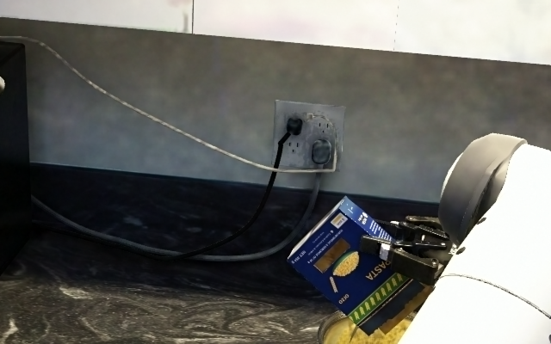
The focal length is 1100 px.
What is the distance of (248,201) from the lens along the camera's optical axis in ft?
6.11

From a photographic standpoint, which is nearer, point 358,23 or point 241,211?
point 358,23

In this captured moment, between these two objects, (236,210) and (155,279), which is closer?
(155,279)

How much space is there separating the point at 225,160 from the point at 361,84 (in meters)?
0.27

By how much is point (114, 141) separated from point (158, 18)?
0.48 meters

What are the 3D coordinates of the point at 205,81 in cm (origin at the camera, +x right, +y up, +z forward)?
(-11.5, 14.9, 180.6)

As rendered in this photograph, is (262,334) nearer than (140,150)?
Yes

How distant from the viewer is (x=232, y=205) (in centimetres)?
186.8

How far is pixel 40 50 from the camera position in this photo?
5.968 ft

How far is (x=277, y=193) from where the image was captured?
1.85 meters

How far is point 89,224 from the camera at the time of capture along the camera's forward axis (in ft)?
6.29

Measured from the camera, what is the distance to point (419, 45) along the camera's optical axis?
1.40m

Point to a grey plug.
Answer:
(318, 148)

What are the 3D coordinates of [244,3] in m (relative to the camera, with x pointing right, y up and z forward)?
(-0.039, 0.217, 1.410)

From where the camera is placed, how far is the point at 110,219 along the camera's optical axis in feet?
6.26

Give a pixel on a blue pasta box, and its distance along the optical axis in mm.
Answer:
[373,303], 1401 mm

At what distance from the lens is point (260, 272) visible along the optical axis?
5.897ft

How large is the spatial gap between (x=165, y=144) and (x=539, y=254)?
3.858 ft

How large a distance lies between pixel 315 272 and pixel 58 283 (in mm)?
509
